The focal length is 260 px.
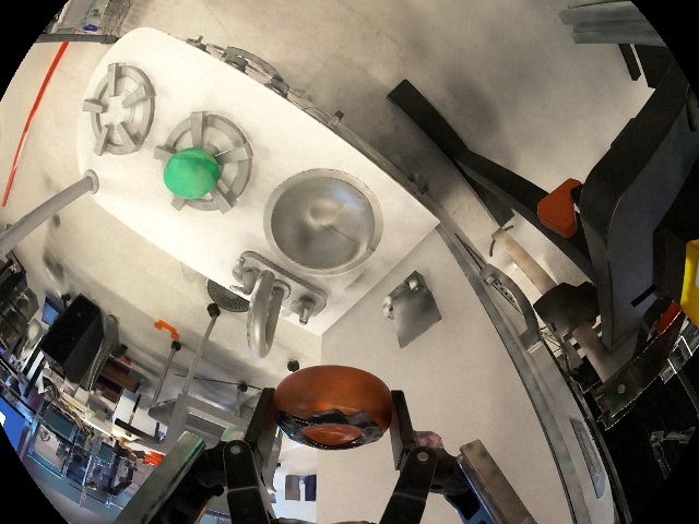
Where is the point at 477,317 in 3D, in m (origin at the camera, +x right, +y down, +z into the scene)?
(0.124, 0.053, 0.232)

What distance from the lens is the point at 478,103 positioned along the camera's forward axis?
0.62 meters

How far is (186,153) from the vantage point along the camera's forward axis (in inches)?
9.17

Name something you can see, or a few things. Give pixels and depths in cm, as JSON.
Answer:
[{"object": "toy doughnut", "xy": [322, 412], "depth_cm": 9.7}, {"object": "green rounded toy", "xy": [192, 178], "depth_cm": 23.9}, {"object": "light grey panel", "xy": [532, 345], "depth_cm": 19.1}]

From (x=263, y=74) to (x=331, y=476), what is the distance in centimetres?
74.4

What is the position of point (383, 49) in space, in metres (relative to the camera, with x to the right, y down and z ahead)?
(0.092, -0.569, 0.546)

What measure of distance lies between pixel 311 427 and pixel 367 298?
1.055 feet

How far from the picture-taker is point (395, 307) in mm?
341

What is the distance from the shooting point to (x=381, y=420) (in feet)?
0.34

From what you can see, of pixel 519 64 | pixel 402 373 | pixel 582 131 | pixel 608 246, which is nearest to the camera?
pixel 608 246

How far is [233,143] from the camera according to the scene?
27.6 cm

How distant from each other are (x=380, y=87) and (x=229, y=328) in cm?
112.3

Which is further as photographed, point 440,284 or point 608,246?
point 440,284

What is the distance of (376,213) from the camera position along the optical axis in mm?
346

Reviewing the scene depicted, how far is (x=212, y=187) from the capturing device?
0.27m

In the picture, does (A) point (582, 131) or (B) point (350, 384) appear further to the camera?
(A) point (582, 131)

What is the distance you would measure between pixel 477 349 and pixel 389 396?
14.0 cm

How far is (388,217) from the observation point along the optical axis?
1.158ft
